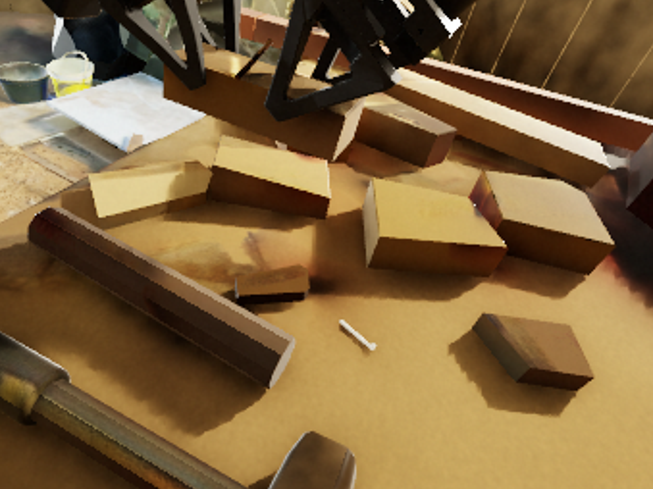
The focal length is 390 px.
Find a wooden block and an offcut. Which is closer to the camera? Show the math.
Wooden block: at (540, 216), depth ~ 37.2 cm
Offcut: at (536, 339), depth ~ 28.4 cm
Depths: 28.4 < 37.2
Closer to the camera: offcut
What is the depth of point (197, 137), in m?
0.48
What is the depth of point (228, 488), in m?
0.18
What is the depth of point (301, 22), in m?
0.19
